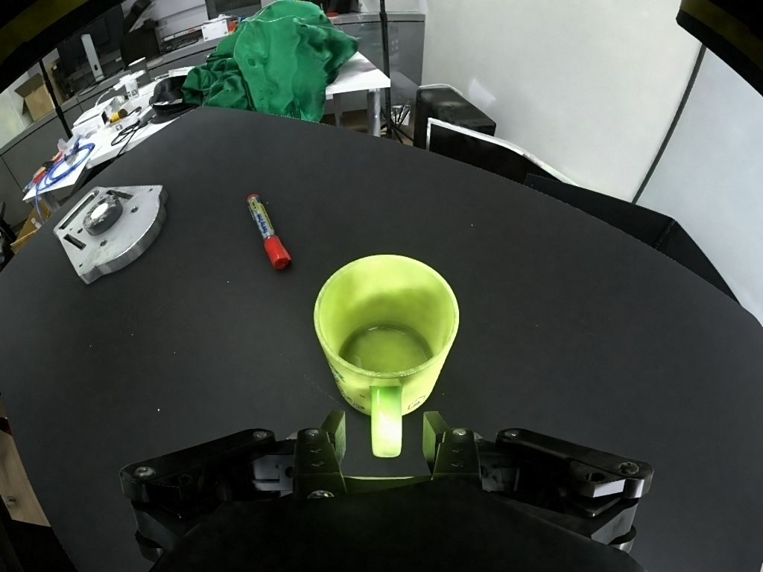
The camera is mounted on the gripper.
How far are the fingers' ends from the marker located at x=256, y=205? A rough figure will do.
about 32cm
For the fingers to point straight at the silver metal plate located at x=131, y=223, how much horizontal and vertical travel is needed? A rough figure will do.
left 35cm, up 18cm
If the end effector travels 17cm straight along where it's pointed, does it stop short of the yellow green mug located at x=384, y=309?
no
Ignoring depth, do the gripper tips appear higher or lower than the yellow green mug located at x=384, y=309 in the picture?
lower
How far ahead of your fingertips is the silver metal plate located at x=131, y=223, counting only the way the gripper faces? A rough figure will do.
about 19cm
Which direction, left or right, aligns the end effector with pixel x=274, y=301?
left
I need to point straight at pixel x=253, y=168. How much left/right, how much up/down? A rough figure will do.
left 20cm, up 28cm
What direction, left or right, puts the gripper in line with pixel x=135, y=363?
left
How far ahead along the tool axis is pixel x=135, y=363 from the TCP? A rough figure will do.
about 11cm
